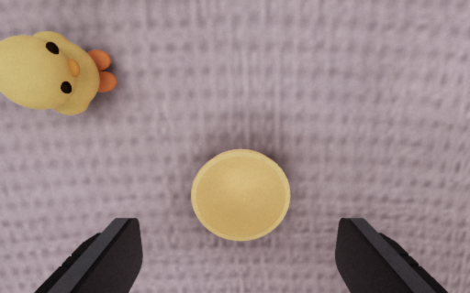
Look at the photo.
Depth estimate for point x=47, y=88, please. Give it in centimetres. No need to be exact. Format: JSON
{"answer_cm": 9}
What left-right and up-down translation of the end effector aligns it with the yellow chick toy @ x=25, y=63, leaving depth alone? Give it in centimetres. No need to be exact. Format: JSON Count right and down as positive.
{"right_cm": -7, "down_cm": -6}
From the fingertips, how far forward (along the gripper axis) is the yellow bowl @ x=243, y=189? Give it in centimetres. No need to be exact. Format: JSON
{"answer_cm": 5}
